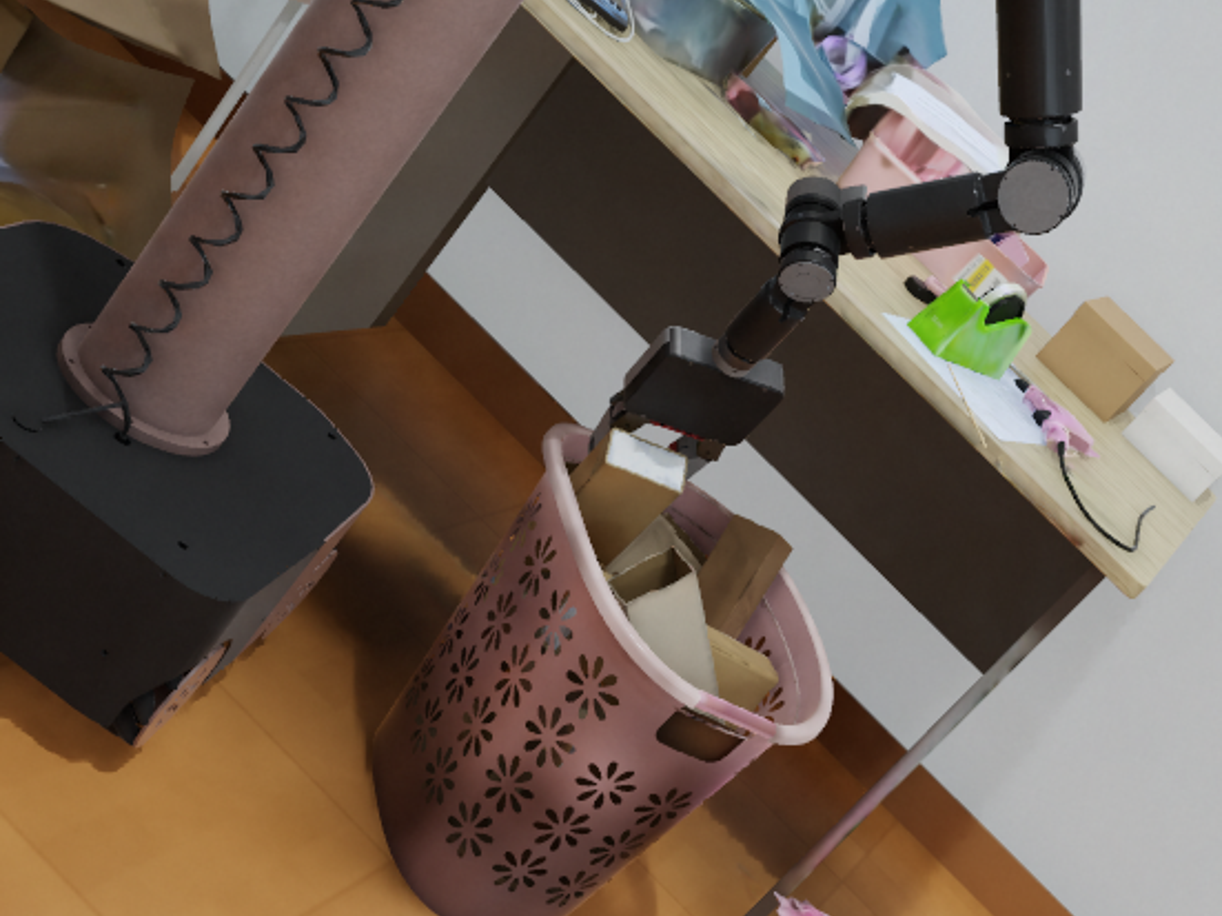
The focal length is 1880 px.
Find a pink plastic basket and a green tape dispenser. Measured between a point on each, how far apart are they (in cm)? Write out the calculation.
Pink plastic basket: at (435, 868), depth ≈ 212.9 cm
Green tape dispenser: at (968, 322), depth ≈ 226.8 cm
Offset in the image plane ≈ 88.7 cm
Depth offset = 226.8 − 212.9 = 13.9 cm
Straight-line distance = √(offset in the image plane² + depth offset²) = √(88.7² + 13.9²) = 89.8 cm
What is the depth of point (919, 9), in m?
2.731
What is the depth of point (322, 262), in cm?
191.6
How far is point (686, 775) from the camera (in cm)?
205.7
